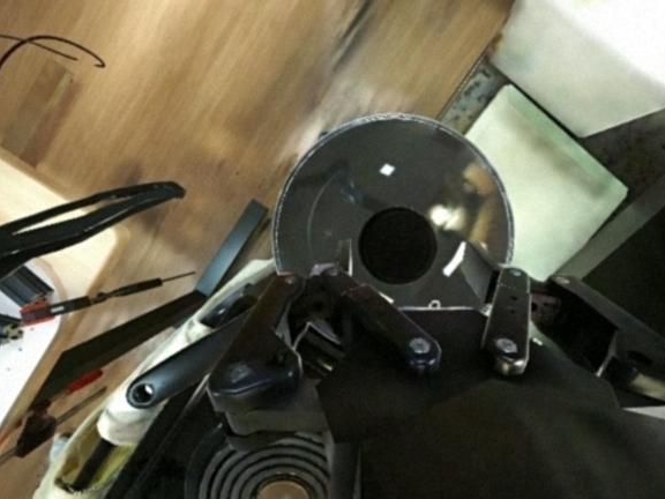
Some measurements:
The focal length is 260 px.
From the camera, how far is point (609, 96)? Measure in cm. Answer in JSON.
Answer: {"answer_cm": 20.8}
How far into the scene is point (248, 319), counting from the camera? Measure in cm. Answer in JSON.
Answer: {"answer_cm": 9.5}
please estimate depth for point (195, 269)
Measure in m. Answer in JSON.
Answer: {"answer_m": 1.287}
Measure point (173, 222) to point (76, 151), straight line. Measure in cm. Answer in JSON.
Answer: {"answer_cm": 47.6}
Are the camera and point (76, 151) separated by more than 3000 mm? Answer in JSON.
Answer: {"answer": false}
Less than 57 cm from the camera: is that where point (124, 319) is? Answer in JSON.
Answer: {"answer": false}
